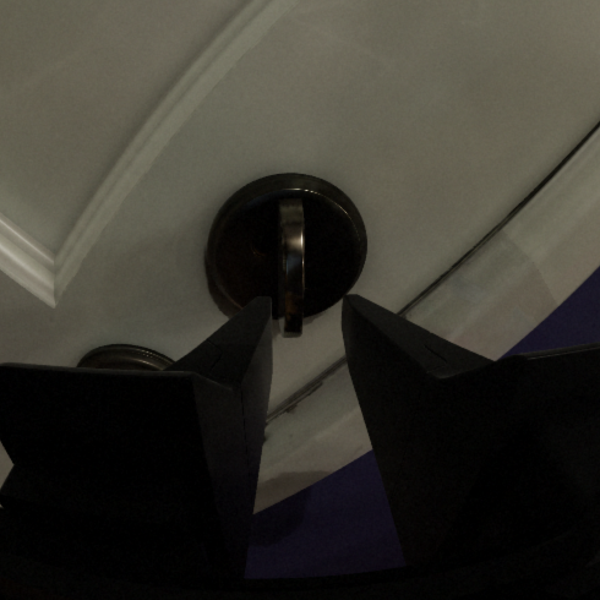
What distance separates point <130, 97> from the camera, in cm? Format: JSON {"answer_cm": 12.8}
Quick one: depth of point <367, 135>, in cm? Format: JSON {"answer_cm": 13.2}
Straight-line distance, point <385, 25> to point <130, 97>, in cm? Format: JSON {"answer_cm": 9.8}
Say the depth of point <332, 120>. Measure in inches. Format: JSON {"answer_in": 5.0}
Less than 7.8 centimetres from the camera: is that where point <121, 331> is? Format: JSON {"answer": false}
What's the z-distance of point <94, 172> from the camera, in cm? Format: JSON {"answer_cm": 14.3}
